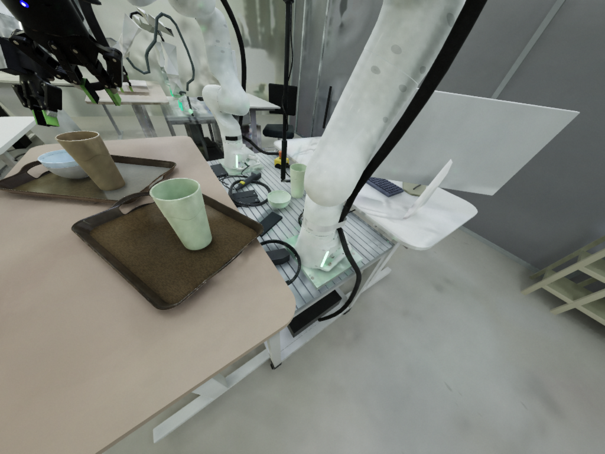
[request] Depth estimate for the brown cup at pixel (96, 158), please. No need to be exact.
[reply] 20 in
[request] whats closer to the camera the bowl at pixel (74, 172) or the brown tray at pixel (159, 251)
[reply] The brown tray
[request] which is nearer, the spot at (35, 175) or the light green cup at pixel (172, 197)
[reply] The light green cup at pixel (172, 197)
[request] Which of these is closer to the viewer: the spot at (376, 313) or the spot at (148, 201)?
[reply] The spot at (148, 201)
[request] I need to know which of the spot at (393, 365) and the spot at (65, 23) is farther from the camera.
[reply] The spot at (393, 365)
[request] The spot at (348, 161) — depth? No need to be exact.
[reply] 12 in
